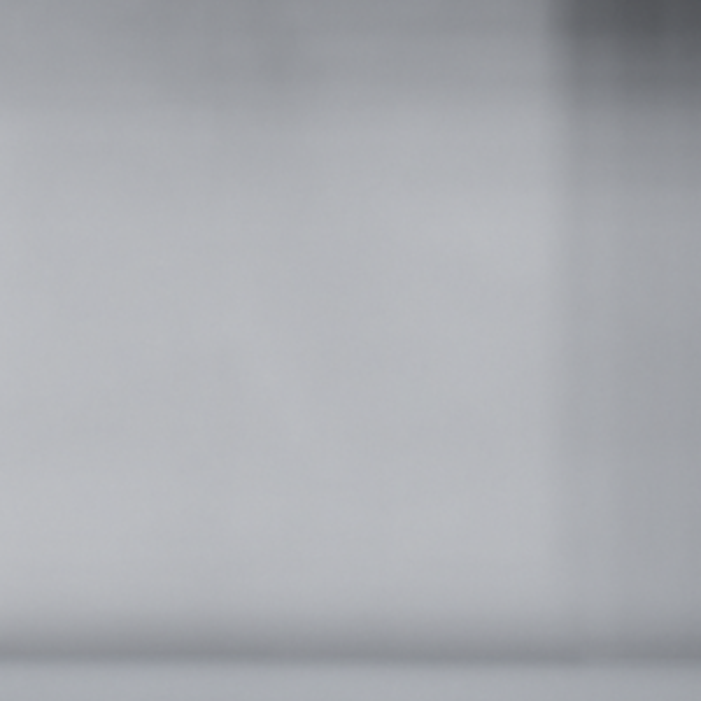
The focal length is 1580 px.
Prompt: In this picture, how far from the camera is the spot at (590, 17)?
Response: ~16.2 cm.

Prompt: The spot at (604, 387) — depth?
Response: ~16.4 cm.

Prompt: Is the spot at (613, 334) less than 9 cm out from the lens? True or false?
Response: False.

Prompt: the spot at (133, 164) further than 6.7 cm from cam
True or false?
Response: True.

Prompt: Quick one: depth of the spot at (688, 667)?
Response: ~16.2 cm.

